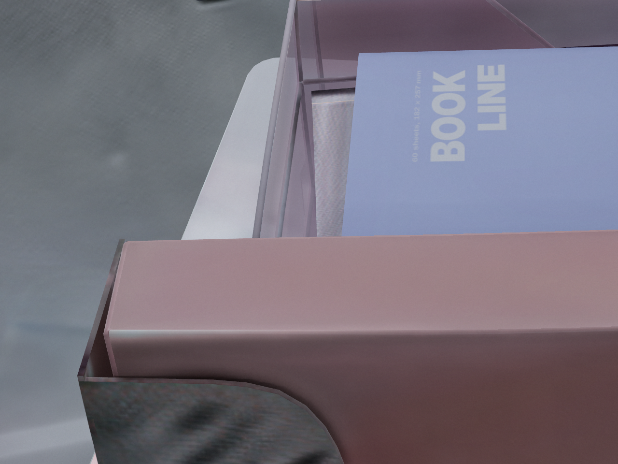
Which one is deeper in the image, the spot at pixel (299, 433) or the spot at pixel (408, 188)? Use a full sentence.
Comparing how far the spot at pixel (408, 188) and the spot at pixel (299, 433) are from the camera, the farther is the spot at pixel (408, 188).
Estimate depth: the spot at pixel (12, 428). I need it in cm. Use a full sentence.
The estimated depth of the spot at pixel (12, 428) from the camera is 208.1 cm.
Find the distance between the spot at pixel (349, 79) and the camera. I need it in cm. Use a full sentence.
Seen from the camera, the spot at pixel (349, 79) lies at a depth of 91.2 cm.
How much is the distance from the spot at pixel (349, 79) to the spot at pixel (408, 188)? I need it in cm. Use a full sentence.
The spot at pixel (408, 188) lies at a distance from the spot at pixel (349, 79) of about 14.6 cm.
